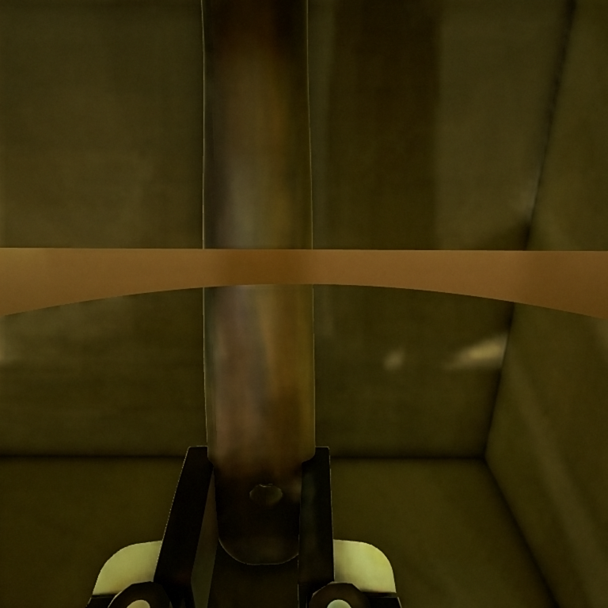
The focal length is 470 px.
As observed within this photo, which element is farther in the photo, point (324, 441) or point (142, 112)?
point (324, 441)

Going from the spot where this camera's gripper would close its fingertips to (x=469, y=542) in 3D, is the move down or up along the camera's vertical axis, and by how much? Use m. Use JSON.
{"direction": "down", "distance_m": 0.021}

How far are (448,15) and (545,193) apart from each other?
0.165ft

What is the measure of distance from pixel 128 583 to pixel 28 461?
9.2 cm

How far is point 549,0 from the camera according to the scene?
0.11m

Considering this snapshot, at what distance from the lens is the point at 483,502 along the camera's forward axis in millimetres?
147

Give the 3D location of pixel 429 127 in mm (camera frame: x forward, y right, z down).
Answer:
(122, 32, -46)

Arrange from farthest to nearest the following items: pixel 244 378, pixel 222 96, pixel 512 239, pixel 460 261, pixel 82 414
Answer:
pixel 82 414
pixel 512 239
pixel 244 378
pixel 222 96
pixel 460 261

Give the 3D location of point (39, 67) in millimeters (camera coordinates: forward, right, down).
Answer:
(117, -65, -58)

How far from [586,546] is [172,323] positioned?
12.0cm

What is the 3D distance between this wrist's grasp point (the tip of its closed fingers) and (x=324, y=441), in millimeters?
39

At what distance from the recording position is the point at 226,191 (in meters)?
0.10

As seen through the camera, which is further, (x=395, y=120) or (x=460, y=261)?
(x=395, y=120)

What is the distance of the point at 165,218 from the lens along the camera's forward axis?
0.433ft

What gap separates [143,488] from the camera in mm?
151

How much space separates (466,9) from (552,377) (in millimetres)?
92

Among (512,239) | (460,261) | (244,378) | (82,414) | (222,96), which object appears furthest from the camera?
(82,414)

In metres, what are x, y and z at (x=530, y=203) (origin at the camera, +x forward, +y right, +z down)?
(0.130, 0.062, -0.028)

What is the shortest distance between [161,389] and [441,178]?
10.7 cm

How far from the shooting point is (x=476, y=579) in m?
0.12

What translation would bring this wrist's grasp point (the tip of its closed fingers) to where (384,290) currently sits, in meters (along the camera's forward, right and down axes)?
(0.012, 0.035, -0.049)

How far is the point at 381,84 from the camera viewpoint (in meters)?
0.12

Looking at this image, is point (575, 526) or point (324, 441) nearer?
point (575, 526)

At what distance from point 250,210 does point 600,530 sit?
100 millimetres

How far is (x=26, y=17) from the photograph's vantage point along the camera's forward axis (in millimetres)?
113

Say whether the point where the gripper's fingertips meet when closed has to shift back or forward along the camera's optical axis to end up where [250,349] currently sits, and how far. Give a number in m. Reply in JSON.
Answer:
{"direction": "back", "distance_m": 0.019}

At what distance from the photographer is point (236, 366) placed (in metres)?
0.11
